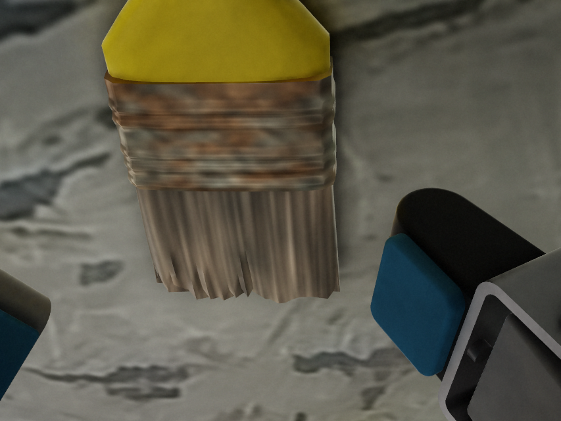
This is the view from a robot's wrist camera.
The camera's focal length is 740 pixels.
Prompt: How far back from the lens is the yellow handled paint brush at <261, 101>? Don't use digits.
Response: sixteen centimetres

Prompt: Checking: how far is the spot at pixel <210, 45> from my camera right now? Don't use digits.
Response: sixteen centimetres

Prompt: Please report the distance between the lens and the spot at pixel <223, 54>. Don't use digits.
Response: sixteen centimetres

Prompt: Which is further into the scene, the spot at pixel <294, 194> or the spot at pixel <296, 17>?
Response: the spot at pixel <294, 194>

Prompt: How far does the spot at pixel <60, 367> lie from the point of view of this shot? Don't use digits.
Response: twenty-seven centimetres

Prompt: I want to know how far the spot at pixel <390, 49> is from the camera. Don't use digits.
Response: seventeen centimetres

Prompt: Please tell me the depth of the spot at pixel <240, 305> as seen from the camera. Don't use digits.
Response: twenty-four centimetres

